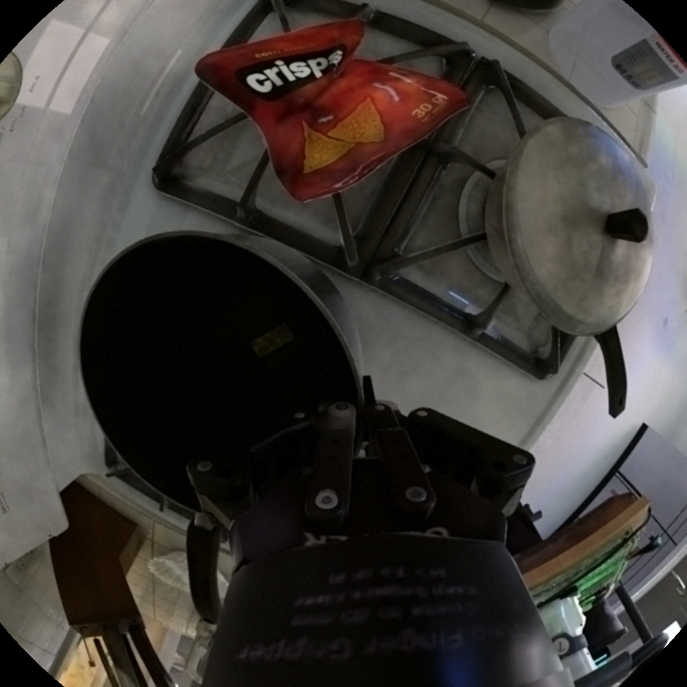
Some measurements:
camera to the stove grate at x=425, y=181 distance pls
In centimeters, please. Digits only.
22.3
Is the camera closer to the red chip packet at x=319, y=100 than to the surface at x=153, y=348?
Yes.
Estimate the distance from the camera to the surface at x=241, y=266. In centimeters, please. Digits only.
20.2
